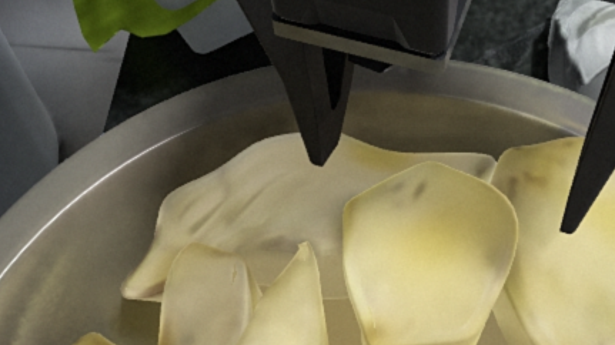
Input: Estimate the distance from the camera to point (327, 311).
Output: ~36.6 cm.
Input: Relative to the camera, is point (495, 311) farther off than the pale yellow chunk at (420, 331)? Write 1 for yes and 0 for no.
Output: 1
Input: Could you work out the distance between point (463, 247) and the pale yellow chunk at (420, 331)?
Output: ~2.7 cm.
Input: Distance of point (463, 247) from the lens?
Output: ~28.9 cm.
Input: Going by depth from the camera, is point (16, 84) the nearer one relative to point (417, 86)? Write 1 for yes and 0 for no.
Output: 0
